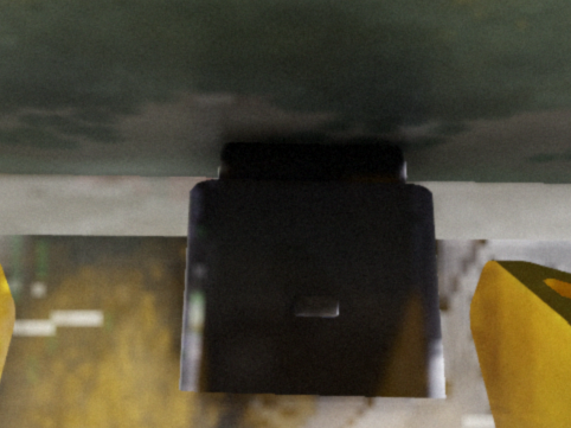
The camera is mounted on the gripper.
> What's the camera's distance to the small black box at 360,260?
0.108 m
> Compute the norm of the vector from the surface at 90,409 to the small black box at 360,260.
0.066 m
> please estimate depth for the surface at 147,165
0.129 m
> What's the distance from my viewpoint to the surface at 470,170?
0.133 m
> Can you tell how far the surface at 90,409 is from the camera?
0.121 m
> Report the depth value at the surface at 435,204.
0.199 m
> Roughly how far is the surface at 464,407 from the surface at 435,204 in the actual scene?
0.086 m
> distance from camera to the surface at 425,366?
0.105 m
